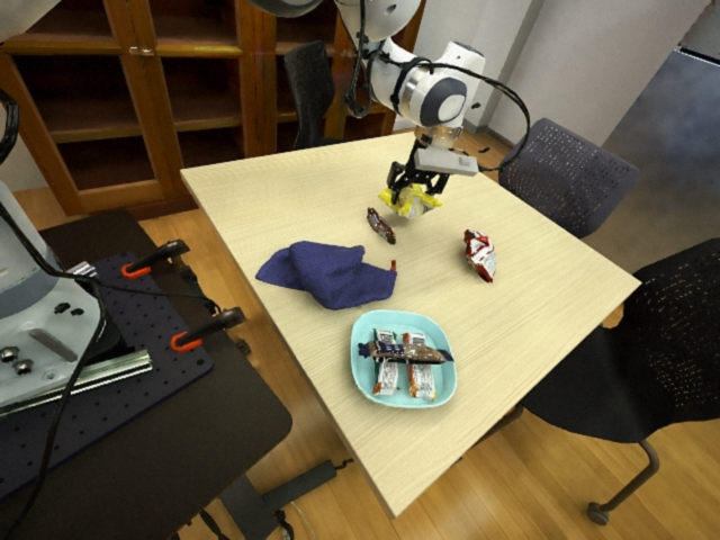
proximity winner the purple-blue cloth at pixel x=345, y=282 vs the spot at pixel x=449, y=277 = purple-blue cloth at pixel x=345, y=282
d(the chair at pixel x=306, y=136, the purple-blue cloth at pixel x=345, y=282) (cm) = 114.0
extra depth of the yellow snack bag at pixel x=412, y=208 over the snack bar at pixel x=405, y=353 (cm) = 24.3
farther item, the chair at pixel x=306, y=136 vs the spot at pixel x=485, y=318 = chair at pixel x=306, y=136
